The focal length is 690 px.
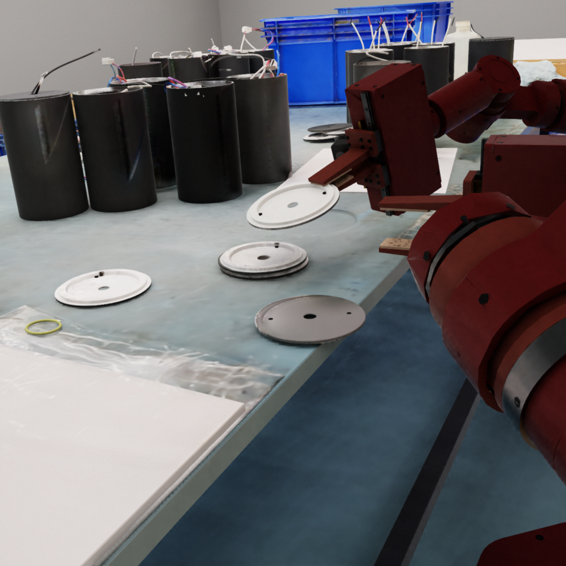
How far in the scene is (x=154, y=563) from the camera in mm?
1449

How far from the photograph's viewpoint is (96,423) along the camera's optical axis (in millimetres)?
445

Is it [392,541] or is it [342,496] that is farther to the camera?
[342,496]

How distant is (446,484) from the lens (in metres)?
1.633

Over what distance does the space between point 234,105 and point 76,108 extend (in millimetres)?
213

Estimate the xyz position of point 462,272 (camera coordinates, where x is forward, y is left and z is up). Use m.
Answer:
(0.304, -0.079, 0.005)

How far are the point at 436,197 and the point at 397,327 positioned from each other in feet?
6.310

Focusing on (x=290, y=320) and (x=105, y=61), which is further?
(x=105, y=61)

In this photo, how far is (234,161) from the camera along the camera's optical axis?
0.975m

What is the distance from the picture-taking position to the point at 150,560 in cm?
145.8

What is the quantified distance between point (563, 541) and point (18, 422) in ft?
3.196

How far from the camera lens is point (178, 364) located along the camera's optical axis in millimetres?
525

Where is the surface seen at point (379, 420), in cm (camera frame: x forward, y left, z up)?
(189.9, -26.7, -38.0)

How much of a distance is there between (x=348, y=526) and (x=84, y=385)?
1163 millimetres

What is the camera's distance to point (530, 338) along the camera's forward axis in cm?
26.5

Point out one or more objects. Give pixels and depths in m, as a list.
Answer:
- round white cap [132,280]: 0.700 m

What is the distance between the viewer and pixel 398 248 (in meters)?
0.560
